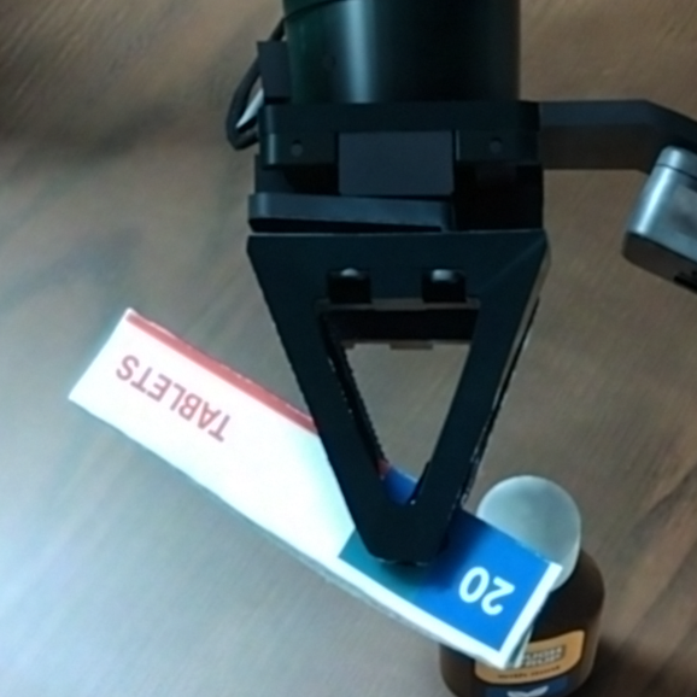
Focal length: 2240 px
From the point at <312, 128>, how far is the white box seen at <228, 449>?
7.7 cm

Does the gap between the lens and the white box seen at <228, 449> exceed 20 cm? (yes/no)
yes

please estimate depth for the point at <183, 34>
87.1 cm

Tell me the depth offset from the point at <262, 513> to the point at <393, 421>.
27.0 cm

